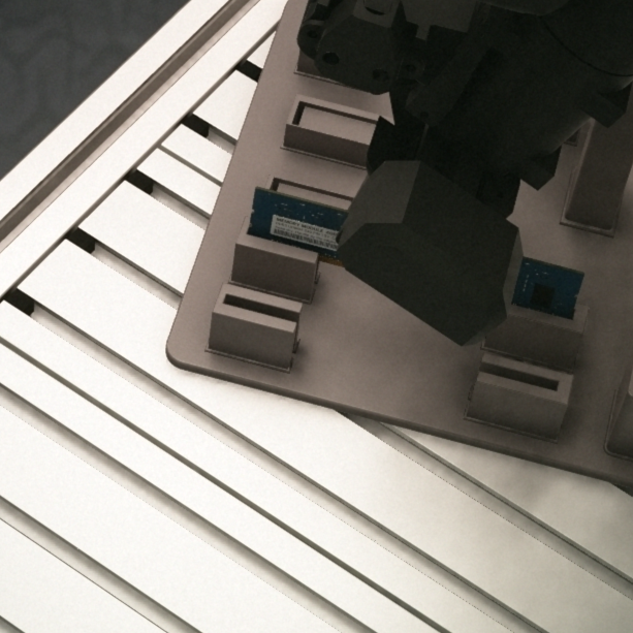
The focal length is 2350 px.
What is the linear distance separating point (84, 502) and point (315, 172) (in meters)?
0.186

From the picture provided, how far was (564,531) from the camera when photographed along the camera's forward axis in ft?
2.984

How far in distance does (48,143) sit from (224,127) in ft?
0.250

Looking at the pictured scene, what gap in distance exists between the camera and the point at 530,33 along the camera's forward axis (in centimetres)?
81.1

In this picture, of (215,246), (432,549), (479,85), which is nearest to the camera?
(479,85)

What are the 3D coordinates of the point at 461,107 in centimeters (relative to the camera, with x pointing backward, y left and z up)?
(-83.9, -5.2, 7.5)

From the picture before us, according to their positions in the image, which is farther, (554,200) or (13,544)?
(554,200)

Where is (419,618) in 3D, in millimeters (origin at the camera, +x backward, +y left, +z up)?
(-882, -39, -113)

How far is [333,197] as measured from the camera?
38.17 inches

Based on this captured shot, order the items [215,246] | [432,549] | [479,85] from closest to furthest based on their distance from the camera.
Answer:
1. [479,85]
2. [432,549]
3. [215,246]

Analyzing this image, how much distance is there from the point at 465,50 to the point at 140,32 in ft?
4.192

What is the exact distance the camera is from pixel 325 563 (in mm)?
891

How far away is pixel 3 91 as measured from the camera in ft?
6.611

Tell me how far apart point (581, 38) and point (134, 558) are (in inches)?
10.16

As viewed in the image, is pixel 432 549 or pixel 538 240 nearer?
pixel 432 549

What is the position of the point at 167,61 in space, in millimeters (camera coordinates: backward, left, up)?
(-1030, 65, 112)

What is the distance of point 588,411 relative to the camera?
93.6cm

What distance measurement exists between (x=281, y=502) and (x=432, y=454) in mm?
66

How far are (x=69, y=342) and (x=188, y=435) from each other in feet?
0.226

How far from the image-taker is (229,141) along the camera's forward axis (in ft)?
3.339

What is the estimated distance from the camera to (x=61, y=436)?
0.923 meters

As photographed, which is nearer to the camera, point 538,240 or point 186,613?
point 186,613

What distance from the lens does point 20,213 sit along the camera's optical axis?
0.984 meters
